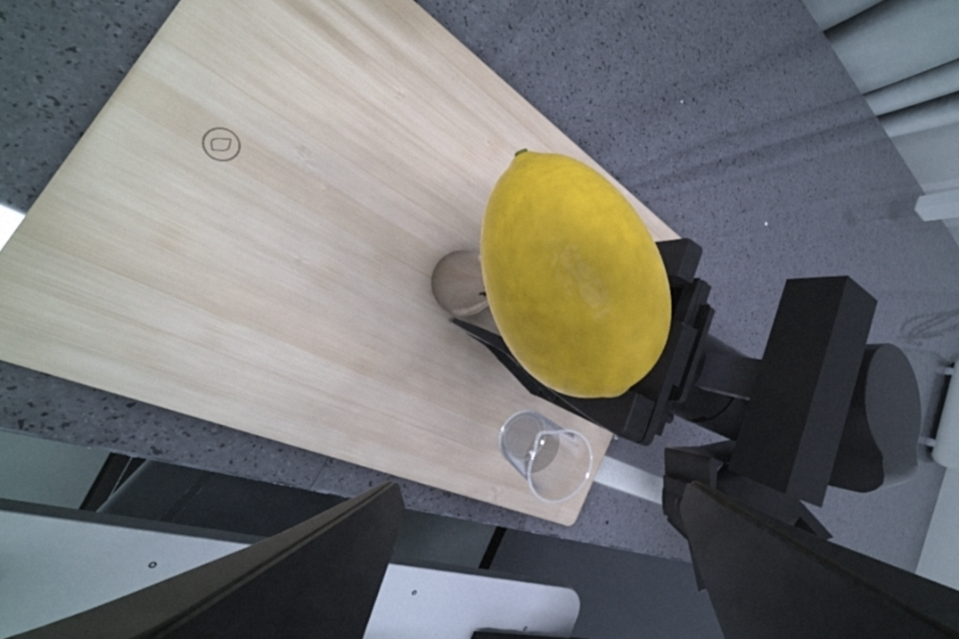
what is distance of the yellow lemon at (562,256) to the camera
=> about 4.7 inches
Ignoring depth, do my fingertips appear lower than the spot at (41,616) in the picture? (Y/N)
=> N
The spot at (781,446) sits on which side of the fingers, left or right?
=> right
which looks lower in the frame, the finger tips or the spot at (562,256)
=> the finger tips
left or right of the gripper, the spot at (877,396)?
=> right
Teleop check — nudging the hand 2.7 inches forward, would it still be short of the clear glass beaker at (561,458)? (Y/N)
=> Y
